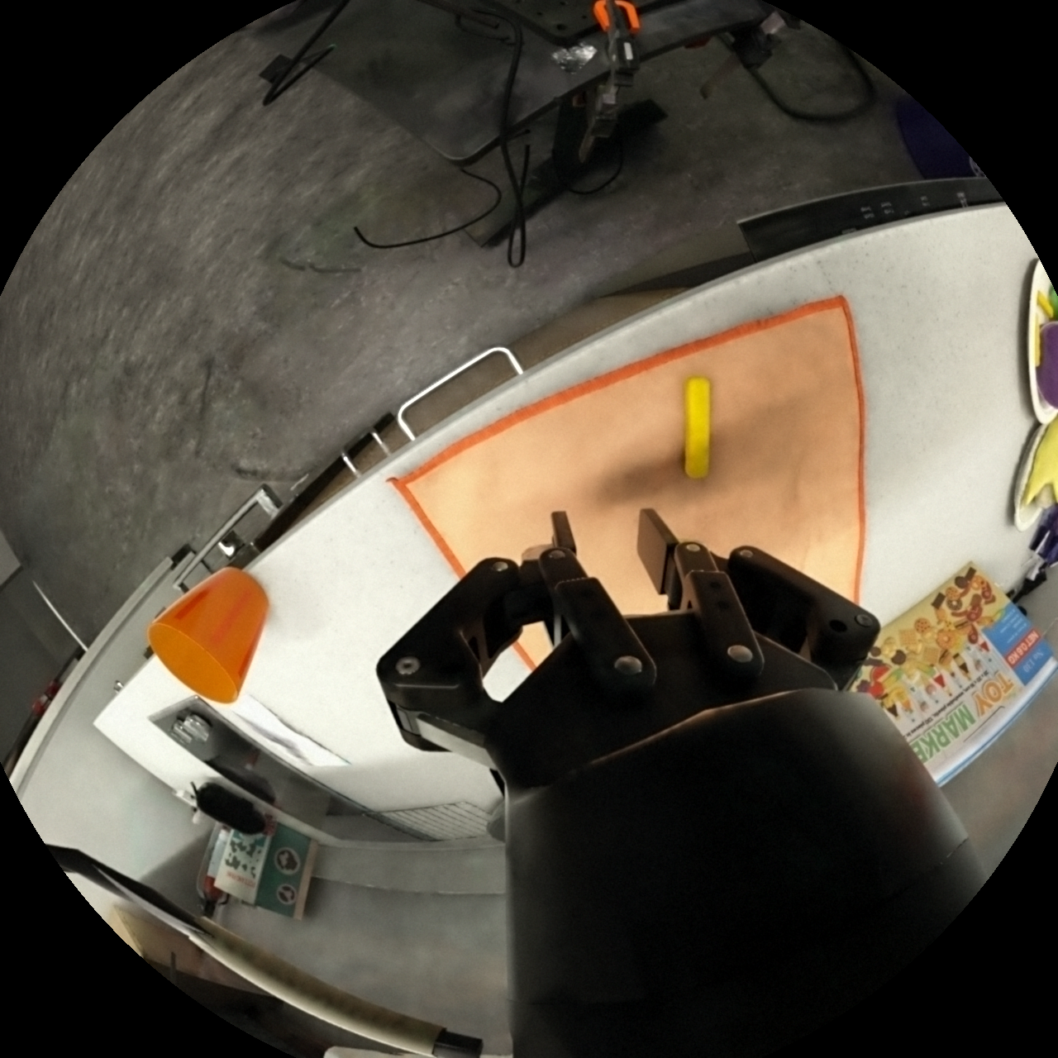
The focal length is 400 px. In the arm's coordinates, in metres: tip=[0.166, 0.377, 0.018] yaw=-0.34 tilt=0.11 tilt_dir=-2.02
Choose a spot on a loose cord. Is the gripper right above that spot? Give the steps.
Loose cord: pixel (508, 165)
Spot straight below the gripper: (589, 490)
Error right in the picture ≈ -0.040 m
Error up in the picture ≈ 0.226 m
Picture right, in the arm's axes = (cos(yaw), sin(yaw)) = (cos(-0.34), sin(-0.34)) = (0.943, -0.333)
Picture up, in the arm's axes = (-sin(yaw), cos(yaw)) = (0.333, 0.943)
Move = error right × picture right + error up × picture up = -0.040 × (0.943, -0.333) + 0.226 × (0.333, 0.943) = (0.038, 0.226) m
New position = tip + move = (0.166, 0.377) + (0.038, 0.226) = (0.204, 0.603) m
Length of the move = √(0.038² + 0.226²) = 0.229 m
Lined up (within 0.02 m)? 0.229 ≥ 0.02, so no
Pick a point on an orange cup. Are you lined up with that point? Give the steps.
Orange cup: pixel (226, 612)
Spot straight below the gripper: (589, 490)
Error right in the picture ≈ -0.230 m
Error up in the picture ≈ -0.052 m
Picture right, in the arm's axes = (cos(yaw), sin(yaw)) = (cos(-0.34), sin(-0.34)) = (0.943, -0.333)
Picture up, in the arm's axes = (-sin(yaw), cos(yaw)) = (0.333, 0.943)
Move = error right × picture right + error up × picture up = -0.230 × (0.943, -0.333) + (-0.052) × (0.333, 0.943) = (-0.234, 0.028) m
New position = tip + move = (0.166, 0.377) + (-0.234, 0.028) = (-0.068, 0.405) m
Length of the move = √((-0.234)² + 0.028²) = 0.236 m
Lined up (within 0.02 m)? 0.236 ≥ 0.02, so no
